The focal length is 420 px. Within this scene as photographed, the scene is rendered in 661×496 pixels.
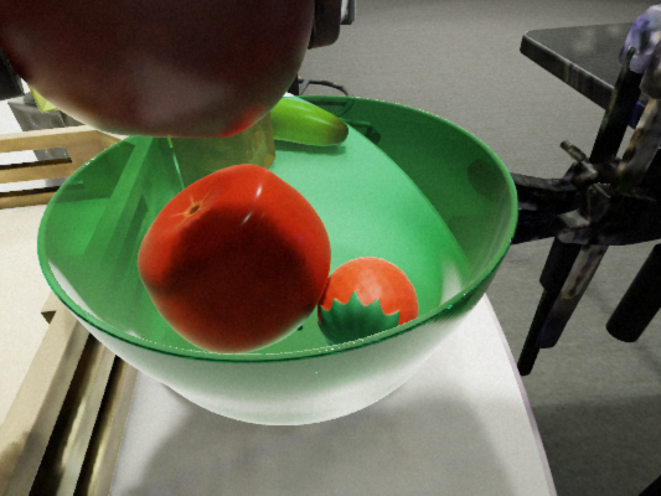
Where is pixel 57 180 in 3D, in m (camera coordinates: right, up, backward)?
(-0.211, 0.052, -0.320)

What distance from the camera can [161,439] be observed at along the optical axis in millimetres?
162

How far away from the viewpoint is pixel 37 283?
8.73 inches

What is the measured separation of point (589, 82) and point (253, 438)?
1.050 ft

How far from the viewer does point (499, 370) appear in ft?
0.59

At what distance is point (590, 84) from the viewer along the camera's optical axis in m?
0.30

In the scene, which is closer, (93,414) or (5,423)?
(5,423)

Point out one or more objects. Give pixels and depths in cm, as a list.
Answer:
- red fruit [232,290]: 13.8 cm

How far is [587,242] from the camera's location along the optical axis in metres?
0.28

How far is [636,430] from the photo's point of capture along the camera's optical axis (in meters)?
0.90

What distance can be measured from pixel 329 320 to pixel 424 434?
0.06 m

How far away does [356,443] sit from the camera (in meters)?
0.16

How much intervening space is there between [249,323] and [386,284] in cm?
5.2

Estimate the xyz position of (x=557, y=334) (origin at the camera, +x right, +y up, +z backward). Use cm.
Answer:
(18.6, -7.1, -35.3)

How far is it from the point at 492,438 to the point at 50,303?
16.6 cm

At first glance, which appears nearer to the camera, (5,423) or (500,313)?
(5,423)

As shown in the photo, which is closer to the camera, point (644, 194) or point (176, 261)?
point (176, 261)

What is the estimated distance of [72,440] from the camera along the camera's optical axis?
127 mm
